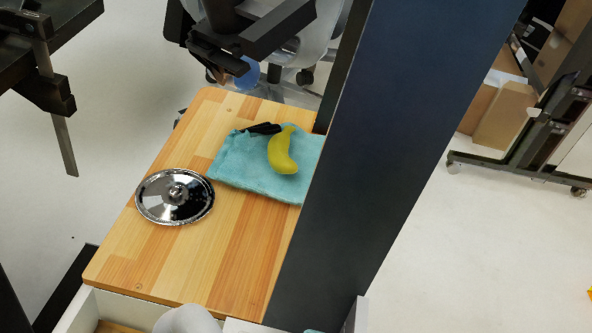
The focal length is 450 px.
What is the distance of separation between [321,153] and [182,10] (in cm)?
173.6

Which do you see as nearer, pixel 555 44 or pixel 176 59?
pixel 176 59

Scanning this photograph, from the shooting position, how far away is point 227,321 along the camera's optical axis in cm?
46.9

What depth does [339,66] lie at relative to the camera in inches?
25.04

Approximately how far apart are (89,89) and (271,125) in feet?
3.968

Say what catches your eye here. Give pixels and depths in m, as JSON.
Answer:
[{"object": "yellow toy banana", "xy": [278, 157], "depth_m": 0.607}]

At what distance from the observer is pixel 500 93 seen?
5.316ft

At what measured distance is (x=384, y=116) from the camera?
0.277 metres

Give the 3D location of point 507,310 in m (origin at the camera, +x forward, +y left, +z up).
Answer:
(1.231, -0.577, -0.392)

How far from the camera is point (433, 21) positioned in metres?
0.234

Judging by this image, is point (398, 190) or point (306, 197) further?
point (306, 197)

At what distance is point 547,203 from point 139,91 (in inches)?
59.86

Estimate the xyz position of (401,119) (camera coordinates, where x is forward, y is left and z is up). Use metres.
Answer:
(0.276, -0.065, 0.029)

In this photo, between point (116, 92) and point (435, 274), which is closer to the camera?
point (435, 274)

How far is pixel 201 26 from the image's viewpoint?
1.796 ft

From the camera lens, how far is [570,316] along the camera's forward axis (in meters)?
1.251

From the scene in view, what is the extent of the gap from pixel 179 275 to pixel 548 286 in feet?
3.974

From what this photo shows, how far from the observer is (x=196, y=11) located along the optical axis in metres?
1.247
